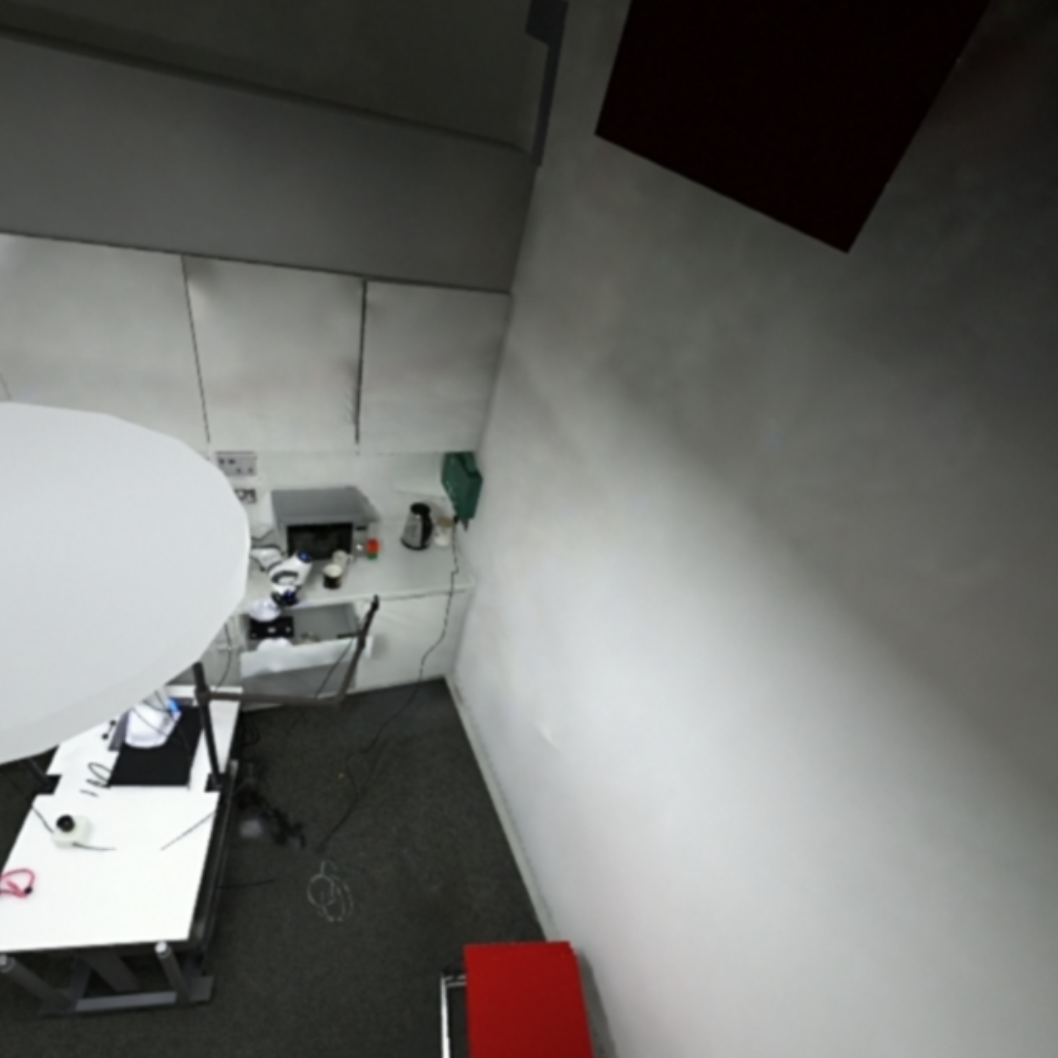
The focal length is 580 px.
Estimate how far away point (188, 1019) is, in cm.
230.4
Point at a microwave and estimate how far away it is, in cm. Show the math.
Pixel: (305, 510)
Edge pixels: (273, 525), (369, 523)
Size in pixels = sqrt((369 - 273)^2 + (525 - 523)^2) = 96 px
Physical size: about 44.8 cm
Depth = focal length * physical size / size in pixels = 580 * 44.8 / 96 = 270.7 cm
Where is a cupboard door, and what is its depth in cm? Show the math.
Pixel: (248, 325)
Edge pixels: (273, 265), (273, 451)
Size in pixels = 451 - 265 = 186 px
Physical size: about 71.0 cm
Depth = focal length * physical size / size in pixels = 580 * 71.0 / 186 = 221.4 cm
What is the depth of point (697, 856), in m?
1.742
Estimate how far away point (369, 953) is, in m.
2.599
